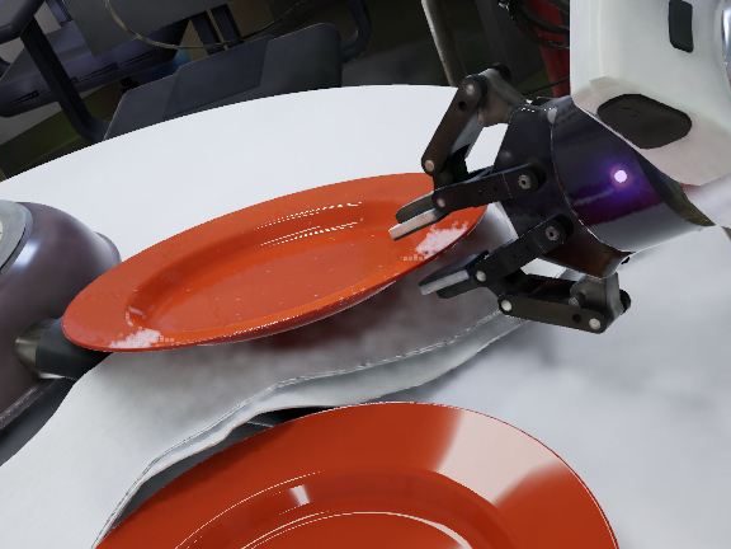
the red plate at column 215, row 273 depth:
68.3 cm.
lens-to-point at column 691, row 458 distance:
44.2 cm.
the point at column 666, row 520 camera distance:
42.0 cm.
nearer to lens (the point at column 609, row 158 / the point at column 97, row 436):
The point at column 609, row 158.
which nearer the point at column 631, row 406 vs the point at column 185, row 224:
The point at column 631, row 406.
